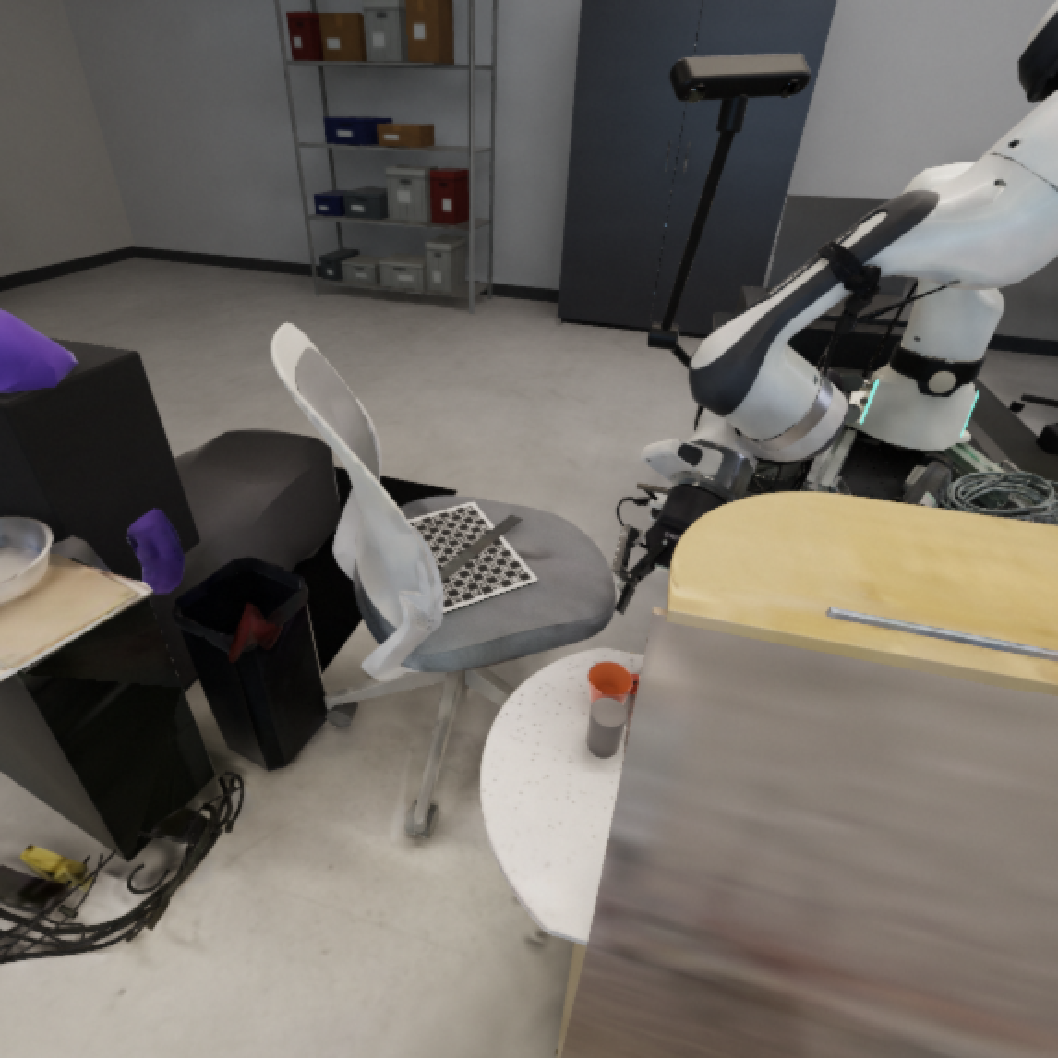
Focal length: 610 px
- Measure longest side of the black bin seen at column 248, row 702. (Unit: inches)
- Roughly 17.5 in.
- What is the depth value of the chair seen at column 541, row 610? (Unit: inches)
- Roughly 43.8 in.
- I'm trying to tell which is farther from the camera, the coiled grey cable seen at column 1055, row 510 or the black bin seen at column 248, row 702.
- The black bin.
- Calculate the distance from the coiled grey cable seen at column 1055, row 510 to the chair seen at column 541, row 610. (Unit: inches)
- Roughly 29.4 in.
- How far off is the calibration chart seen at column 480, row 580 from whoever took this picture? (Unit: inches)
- Roughly 45.6 in.
